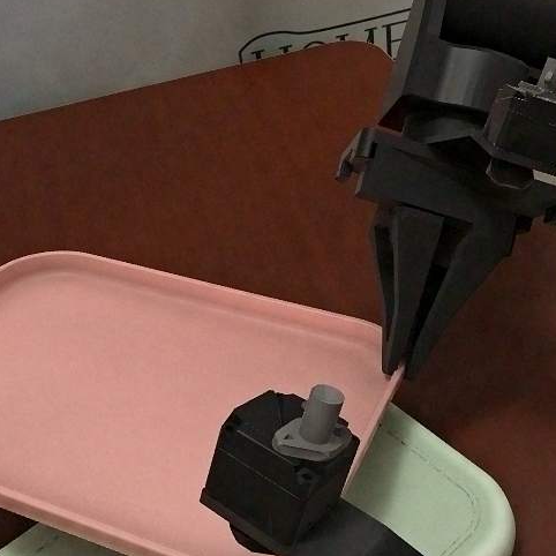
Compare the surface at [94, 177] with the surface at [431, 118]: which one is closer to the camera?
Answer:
surface at [431, 118]
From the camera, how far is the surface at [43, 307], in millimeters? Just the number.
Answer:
417
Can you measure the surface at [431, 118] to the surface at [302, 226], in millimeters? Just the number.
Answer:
229
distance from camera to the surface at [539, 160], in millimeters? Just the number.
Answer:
260
